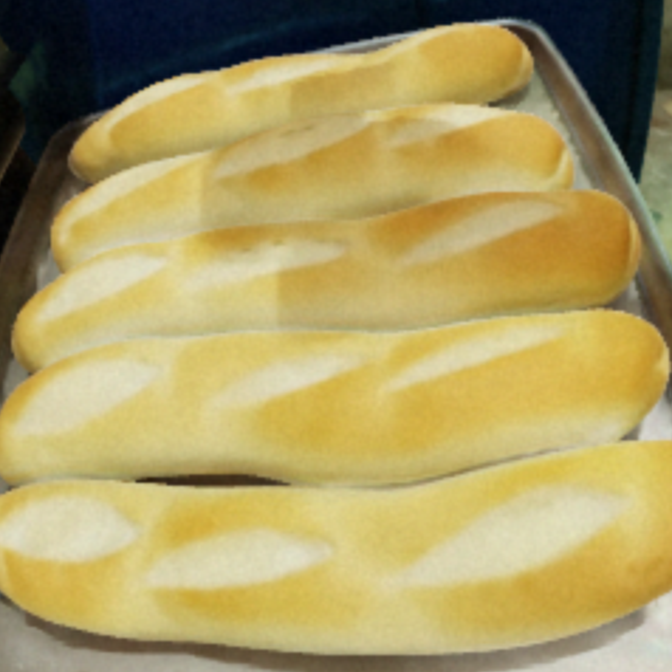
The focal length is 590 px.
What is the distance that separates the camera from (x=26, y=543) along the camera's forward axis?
0.785 ft

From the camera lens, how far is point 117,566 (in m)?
0.228

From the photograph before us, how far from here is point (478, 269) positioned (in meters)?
0.278

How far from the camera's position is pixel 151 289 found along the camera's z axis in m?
0.309

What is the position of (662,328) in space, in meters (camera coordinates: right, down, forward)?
(0.178, -0.004, 0.287)

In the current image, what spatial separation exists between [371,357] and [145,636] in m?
0.162

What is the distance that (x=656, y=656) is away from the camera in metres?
0.210

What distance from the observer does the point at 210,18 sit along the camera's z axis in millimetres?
494

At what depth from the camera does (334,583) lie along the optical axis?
20.7cm

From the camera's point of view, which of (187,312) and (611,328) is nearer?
(611,328)

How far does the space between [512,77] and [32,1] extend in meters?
0.434

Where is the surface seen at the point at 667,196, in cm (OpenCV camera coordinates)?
(93.7, -37.7, 143.4)

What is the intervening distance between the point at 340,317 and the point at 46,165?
13.85 inches

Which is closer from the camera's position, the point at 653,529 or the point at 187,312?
the point at 653,529

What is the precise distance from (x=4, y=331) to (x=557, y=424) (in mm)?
381

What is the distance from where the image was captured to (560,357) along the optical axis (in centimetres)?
23.0
